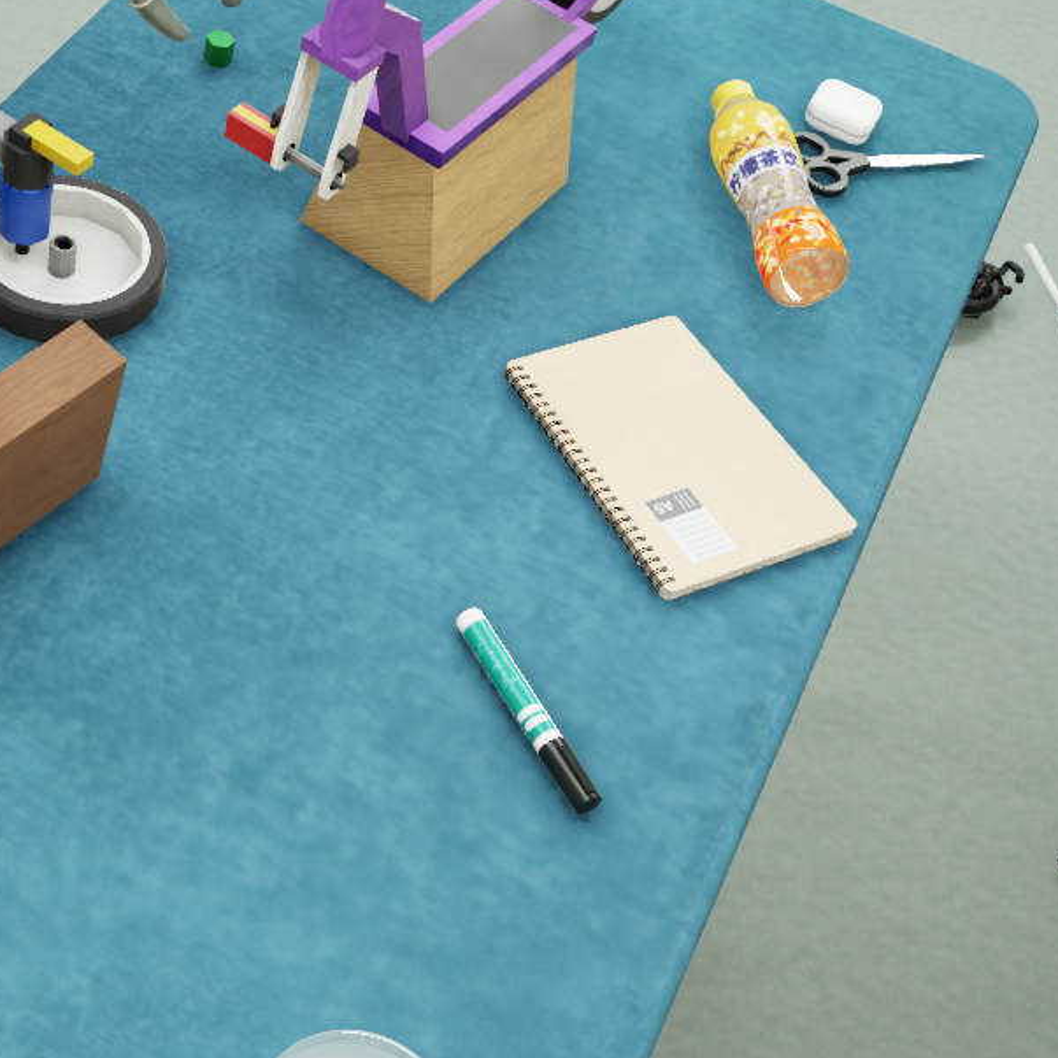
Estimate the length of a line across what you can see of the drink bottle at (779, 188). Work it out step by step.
Actual size: about 5.3 cm
Edges: (738, 207), (806, 177)
Size in pixels = sqrt((806 - 738)^2 + (207 - 177)^2) = 74 px
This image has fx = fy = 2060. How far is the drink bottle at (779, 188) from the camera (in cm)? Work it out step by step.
Depth = focal length * actual size / size in pixels = 2060 * 5.3 / 74 = 147.5 cm
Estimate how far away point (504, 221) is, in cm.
148.4
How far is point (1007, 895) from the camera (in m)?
2.178
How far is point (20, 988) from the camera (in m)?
1.060
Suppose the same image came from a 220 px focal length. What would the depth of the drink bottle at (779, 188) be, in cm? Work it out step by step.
Depth = focal length * actual size / size in pixels = 220 * 5.3 / 74 = 15.8 cm
